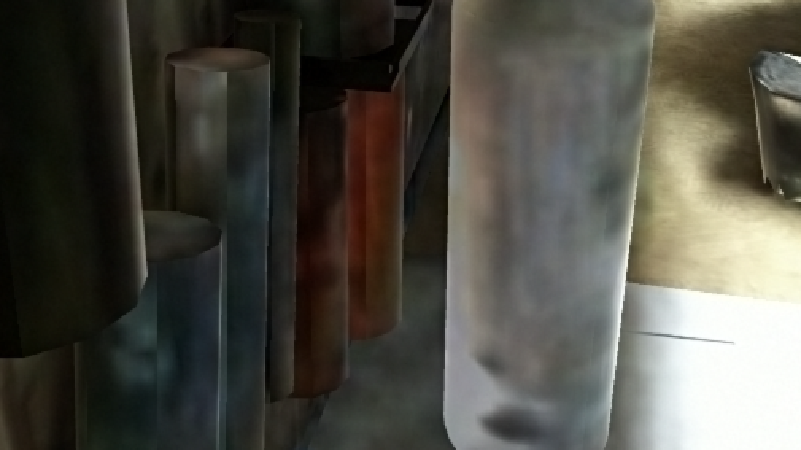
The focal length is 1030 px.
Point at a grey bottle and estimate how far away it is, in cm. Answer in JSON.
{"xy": [528, 256], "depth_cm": 26.7}
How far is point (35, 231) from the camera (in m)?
0.096
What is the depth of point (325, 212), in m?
0.227
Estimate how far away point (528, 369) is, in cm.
28.3
